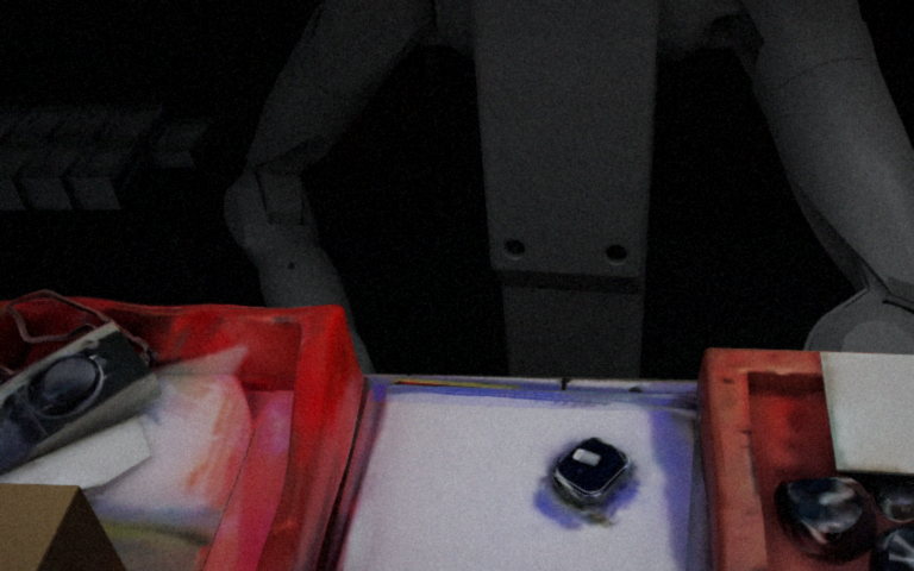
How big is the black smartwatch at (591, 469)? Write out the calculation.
Physical span ≈ 4.1 cm
Endpoints: (571, 449), (612, 491)
Span in the image = √((612 - 571)² + (491 - 449)²) = 59 px
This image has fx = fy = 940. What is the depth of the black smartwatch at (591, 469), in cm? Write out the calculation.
Distance = focal length · physical span / span in the image = 940 · 4.1 / 59 = 65.3 cm
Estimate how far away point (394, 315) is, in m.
2.862
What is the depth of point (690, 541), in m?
0.592
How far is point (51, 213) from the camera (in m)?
2.357
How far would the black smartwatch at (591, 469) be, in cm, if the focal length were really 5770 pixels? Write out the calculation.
Distance = focal length · physical span / span in the image = 5770 · 4.1 / 59 = 401.0 cm
